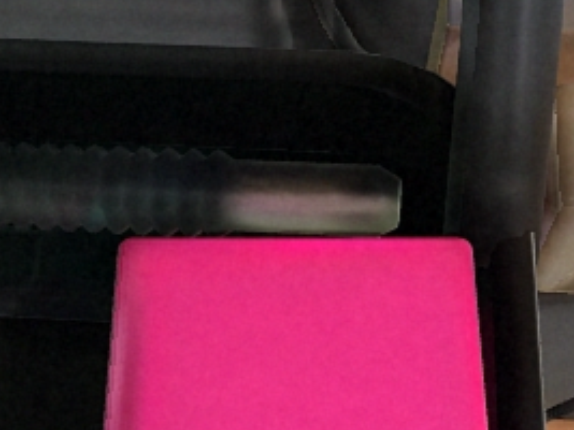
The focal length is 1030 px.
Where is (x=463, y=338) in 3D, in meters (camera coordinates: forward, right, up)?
(0.200, 0.034, -0.024)

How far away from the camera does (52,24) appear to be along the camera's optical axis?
12.10 inches

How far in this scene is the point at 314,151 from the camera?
275mm

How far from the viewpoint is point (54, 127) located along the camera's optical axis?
0.894 ft

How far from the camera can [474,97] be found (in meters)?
0.230

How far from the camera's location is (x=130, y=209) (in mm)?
242

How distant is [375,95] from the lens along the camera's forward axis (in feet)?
0.832

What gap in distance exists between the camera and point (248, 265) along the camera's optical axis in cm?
20.7

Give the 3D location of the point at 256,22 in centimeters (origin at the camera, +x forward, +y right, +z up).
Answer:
(30.1, -0.9, 5.5)

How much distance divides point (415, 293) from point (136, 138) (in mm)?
103

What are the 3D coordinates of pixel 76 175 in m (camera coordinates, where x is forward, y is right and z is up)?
(0.245, -0.050, 0.009)

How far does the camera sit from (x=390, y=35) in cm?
30.2

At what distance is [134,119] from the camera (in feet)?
0.880

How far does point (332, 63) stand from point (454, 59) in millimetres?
45
